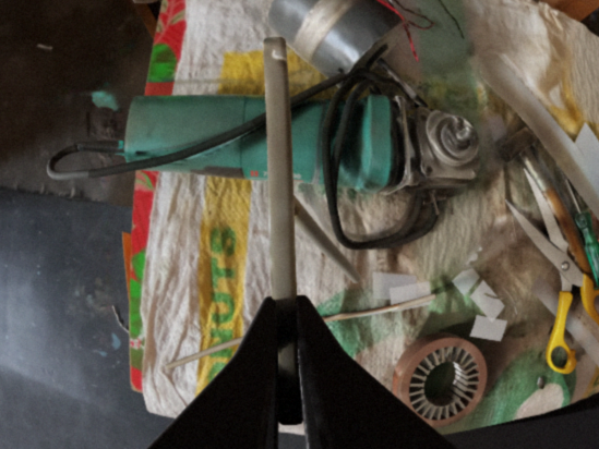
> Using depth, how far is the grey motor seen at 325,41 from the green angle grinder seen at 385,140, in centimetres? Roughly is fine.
9
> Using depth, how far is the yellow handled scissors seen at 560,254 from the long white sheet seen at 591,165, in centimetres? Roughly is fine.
12
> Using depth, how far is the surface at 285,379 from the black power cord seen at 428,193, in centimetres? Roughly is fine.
27
